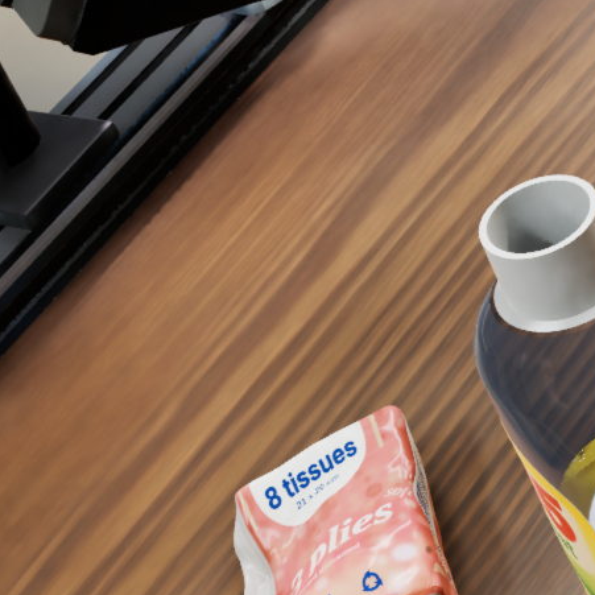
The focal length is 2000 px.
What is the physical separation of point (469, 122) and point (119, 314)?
13.6cm

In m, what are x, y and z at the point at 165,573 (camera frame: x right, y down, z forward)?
(-0.038, 0.080, 0.578)

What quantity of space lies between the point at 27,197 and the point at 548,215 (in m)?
0.35

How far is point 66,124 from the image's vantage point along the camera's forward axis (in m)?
0.73

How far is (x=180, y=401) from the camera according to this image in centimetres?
63.3

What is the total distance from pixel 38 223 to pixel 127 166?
0.04 metres

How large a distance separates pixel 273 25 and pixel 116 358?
170mm

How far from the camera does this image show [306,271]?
0.66 meters

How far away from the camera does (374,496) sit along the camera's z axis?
53.0cm

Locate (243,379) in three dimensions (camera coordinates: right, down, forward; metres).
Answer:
(-0.017, 0.026, 0.629)

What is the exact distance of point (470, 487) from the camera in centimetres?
55.5

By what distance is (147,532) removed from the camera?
0.59m

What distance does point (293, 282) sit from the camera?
2.152 feet

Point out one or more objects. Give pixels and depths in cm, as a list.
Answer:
- pink pocket tissue pack (318, 585): 51.6 cm

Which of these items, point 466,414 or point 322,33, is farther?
point 322,33

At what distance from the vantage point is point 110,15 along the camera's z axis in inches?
13.67
